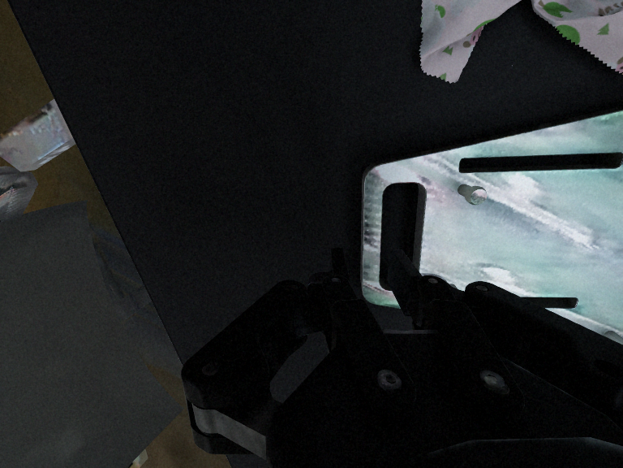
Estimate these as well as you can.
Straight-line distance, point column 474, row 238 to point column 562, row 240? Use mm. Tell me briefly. Estimated: 60 mm.
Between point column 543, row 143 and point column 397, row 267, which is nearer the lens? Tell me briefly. Looks like point column 397, row 267.
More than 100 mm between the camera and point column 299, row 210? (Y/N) Y
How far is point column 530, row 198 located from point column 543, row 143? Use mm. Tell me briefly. ~37 mm
